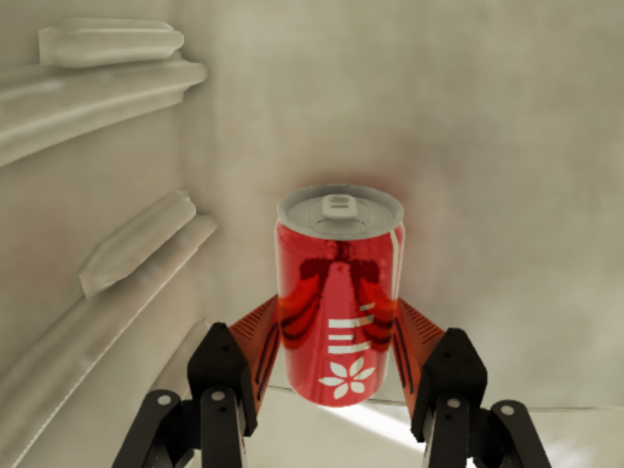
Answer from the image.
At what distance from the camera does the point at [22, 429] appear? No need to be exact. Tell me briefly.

It's roughly 0.09 m from the lens.

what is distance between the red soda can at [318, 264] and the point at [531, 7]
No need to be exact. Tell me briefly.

About 0.16 m apart.

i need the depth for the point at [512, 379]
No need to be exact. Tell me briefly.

The depth is 0.24 m.

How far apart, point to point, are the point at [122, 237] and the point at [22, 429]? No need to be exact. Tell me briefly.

Roughly 0.09 m.

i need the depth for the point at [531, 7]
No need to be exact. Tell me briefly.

Around 0.16 m.

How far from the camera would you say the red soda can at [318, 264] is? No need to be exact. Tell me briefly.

0.15 m or so.

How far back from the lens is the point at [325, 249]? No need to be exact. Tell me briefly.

Roughly 0.15 m from the viewpoint.

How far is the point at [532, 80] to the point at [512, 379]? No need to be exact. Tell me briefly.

Looks like 0.19 m.

